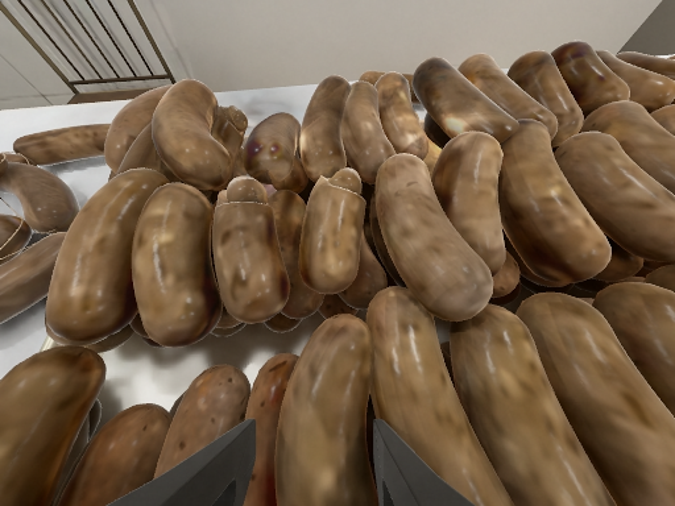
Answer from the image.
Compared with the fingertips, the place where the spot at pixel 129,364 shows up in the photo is higher.
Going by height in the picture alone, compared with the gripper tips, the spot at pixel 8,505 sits lower.
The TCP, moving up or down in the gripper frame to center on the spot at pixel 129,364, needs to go 1.6 cm down.
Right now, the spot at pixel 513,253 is 15.1 cm from the gripper tips.
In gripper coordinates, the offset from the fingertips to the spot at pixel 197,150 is 7.1 cm left, 11.9 cm up and 5.0 cm forward.
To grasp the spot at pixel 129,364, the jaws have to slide left.
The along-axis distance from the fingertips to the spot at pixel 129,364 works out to 7.7 cm.
